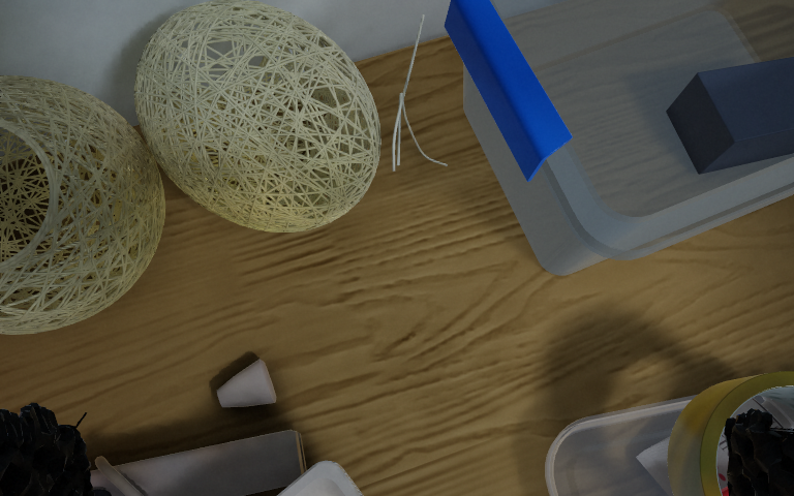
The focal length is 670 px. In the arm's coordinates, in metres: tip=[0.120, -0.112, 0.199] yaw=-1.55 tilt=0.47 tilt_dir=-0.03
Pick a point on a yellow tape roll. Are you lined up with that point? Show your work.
Yellow tape roll: at (691, 432)
Going straight down, the gripper lands at: (386, 463)
Error right in the image: about 0.141 m
Error up in the image: about 0.013 m
Image right, in the arm's axes = (cos(yaw), sin(yaw)) = (cos(-1.55), sin(-1.55)) = (0.021, -1.000)
Image up, in the arm's axes = (-sin(yaw), cos(yaw)) = (1.000, 0.021)
Move = error right * image right + error up * image up = 0.141 * (0.021, -1.000) + 0.013 * (1.000, 0.021) = (0.016, -0.141) m
New position = tip + move = (0.120, -0.112) + (0.016, -0.141) = (0.136, -0.253) m
Length of the move = sqrt(0.016^2 + (-0.141)^2) = 0.142 m
Lined up (within 0.02 m)? 0.142 >= 0.02, so no
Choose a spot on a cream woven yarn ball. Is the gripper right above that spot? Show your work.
Cream woven yarn ball: at (207, 12)
Going straight down, the gripper lands at: (386, 463)
Error right in the image: about -0.085 m
Error up in the image: about 0.202 m
Image right, in the arm's axes = (cos(yaw), sin(yaw)) = (cos(-1.55), sin(-1.55)) = (0.021, -1.000)
Image up, in the arm's axes = (-sin(yaw), cos(yaw)) = (1.000, 0.021)
Move = error right * image right + error up * image up = -0.085 * (0.021, -1.000) + 0.202 * (1.000, 0.021) = (0.200, 0.089) m
New position = tip + move = (0.120, -0.112) + (0.200, 0.089) = (0.320, -0.023) m
Length of the move = sqrt(0.200^2 + 0.089^2) = 0.219 m
Lined up (within 0.02 m)? 0.219 >= 0.02, so no
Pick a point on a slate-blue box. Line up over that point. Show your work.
Slate-blue box: at (746, 99)
Going straight down, the gripper lands at: (386, 463)
Error right in the image: about 0.210 m
Error up in the image: about 0.202 m
Image right, in the arm's axes = (cos(yaw), sin(yaw)) = (cos(-1.55), sin(-1.55)) = (0.021, -1.000)
Image up, in the arm's axes = (-sin(yaw), cos(yaw)) = (1.000, 0.021)
Move = error right * image right + error up * image up = 0.210 * (0.021, -1.000) + 0.202 * (1.000, 0.021) = (0.206, -0.206) m
New position = tip + move = (0.120, -0.112) + (0.206, -0.206) = (0.326, -0.318) m
Length of the move = sqrt(0.206^2 + (-0.206)^2) = 0.291 m
Lined up before the move (within 0.02 m)? 0.291 >= 0.02, so no
